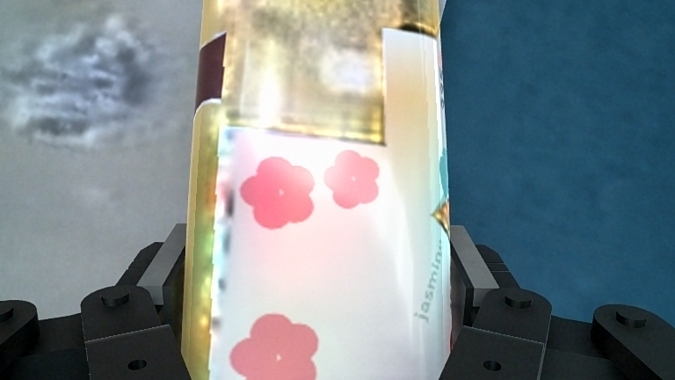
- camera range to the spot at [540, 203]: 26.9 cm
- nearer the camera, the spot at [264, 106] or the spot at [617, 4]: the spot at [264, 106]
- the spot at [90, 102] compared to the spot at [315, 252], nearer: the spot at [315, 252]
